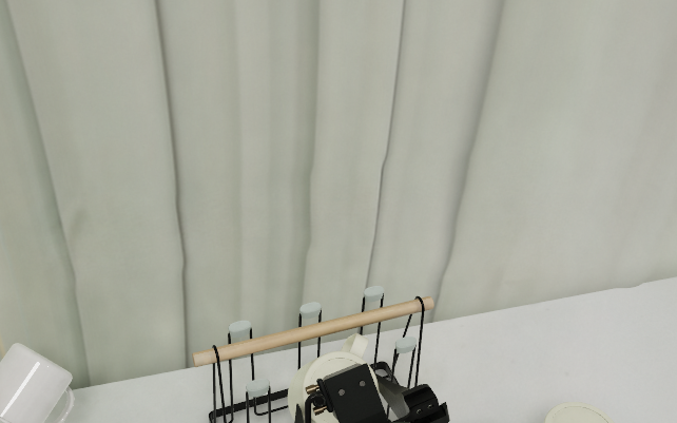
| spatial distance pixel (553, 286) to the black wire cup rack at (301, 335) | 45.4 cm. |
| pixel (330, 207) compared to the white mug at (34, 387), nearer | The white mug at (34, 387). |
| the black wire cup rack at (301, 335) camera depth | 84.6 cm. |
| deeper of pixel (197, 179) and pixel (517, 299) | Pixel (517, 299). |
